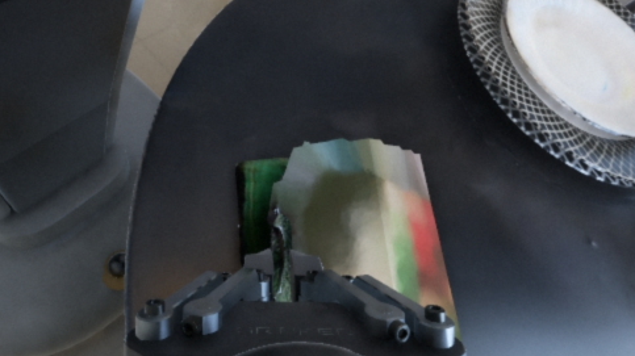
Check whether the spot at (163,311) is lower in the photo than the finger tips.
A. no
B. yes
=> B
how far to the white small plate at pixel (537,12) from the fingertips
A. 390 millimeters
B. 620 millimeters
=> A
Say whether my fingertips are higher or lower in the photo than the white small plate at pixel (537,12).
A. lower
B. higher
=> A
